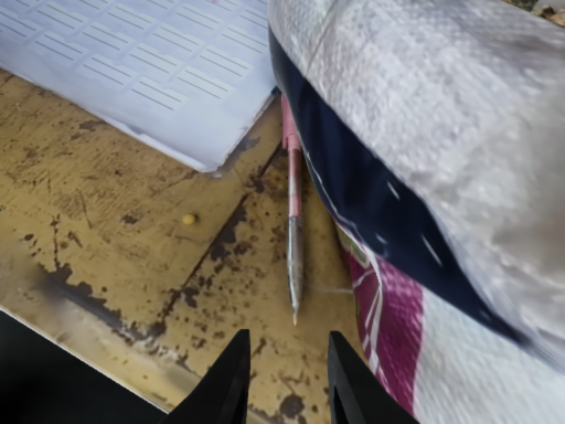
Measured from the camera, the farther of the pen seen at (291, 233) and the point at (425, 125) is the pen seen at (291, 233).
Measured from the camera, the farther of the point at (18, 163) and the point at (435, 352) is the point at (18, 163).
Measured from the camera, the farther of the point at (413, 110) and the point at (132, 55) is the point at (132, 55).
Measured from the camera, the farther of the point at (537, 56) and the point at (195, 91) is the point at (195, 91).
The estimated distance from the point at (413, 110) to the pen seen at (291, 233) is 8 cm.
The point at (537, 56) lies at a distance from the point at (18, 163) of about 22 cm.
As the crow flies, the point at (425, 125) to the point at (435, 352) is 7 cm.
